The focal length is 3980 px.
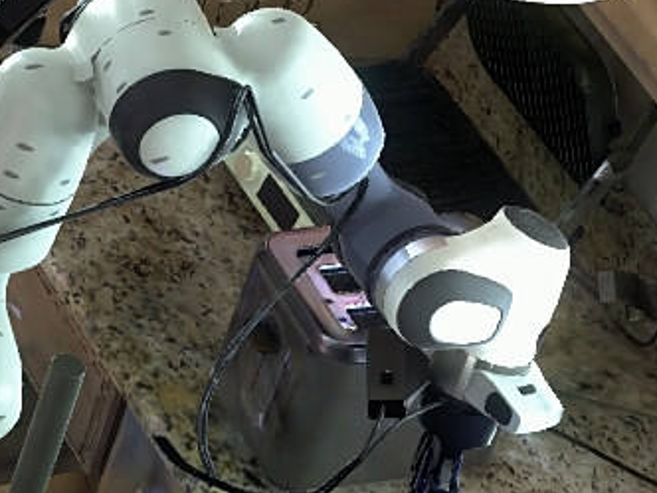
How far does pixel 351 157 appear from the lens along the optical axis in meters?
3.413

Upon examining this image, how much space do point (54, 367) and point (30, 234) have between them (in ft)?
1.008

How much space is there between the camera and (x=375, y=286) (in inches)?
141.77

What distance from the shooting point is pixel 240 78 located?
3329 mm

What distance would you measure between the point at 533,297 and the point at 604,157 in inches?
23.28

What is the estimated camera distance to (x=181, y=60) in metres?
3.292

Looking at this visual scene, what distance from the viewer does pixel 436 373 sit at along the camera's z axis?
144.62 inches

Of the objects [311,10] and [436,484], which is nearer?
[436,484]

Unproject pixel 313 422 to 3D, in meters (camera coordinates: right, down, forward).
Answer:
(-0.014, 0.171, 3.863)

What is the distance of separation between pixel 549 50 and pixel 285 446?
21.58 inches

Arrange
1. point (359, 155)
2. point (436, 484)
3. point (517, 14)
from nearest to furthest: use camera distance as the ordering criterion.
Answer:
point (359, 155) < point (436, 484) < point (517, 14)

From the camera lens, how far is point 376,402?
3.622 metres

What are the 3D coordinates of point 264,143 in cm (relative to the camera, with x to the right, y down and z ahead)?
(-5.5, -8.8, 339.2)

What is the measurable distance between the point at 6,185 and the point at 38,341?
852mm

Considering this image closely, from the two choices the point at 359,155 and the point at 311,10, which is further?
the point at 311,10

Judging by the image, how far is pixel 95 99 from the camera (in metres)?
3.364

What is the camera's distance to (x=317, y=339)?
3.816 metres

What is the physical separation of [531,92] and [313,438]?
1.940 feet

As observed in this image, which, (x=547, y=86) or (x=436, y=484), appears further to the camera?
(x=547, y=86)

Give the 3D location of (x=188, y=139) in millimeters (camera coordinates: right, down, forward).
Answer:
(-115, -88, 3276)

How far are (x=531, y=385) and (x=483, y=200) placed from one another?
1.948 feet

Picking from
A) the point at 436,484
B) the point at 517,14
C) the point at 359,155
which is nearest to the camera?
the point at 359,155

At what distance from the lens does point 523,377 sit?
12.027 ft
